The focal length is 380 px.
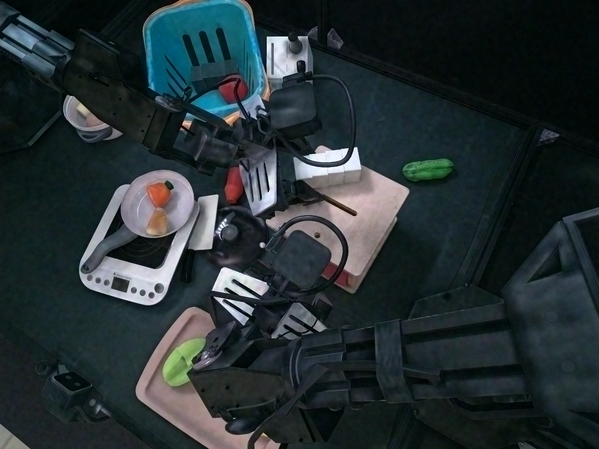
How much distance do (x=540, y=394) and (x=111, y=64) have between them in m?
0.402

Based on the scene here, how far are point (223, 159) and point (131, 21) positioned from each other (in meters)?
0.657

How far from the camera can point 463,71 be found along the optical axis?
0.680 meters

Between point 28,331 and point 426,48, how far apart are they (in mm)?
812

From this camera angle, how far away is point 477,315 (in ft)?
0.613

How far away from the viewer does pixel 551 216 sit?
625 mm

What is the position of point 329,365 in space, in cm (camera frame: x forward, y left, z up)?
(23.0, -1.8, -8.5)

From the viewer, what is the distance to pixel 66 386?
0.523m

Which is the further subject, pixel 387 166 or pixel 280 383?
pixel 387 166

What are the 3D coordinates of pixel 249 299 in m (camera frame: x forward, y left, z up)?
(0.374, 0.049, -0.073)

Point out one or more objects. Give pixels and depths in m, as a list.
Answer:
- toy cleaver [200,232]: 0.633 m
- green toy pea pod [428,170]: 0.637 m

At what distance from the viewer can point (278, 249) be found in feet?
1.246

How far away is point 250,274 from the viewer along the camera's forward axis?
17.81 inches

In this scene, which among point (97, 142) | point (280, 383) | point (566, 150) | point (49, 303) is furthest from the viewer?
point (97, 142)

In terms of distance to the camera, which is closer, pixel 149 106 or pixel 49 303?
pixel 149 106

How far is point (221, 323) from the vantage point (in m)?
0.386

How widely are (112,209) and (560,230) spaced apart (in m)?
0.636

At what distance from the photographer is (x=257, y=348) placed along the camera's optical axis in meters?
0.305
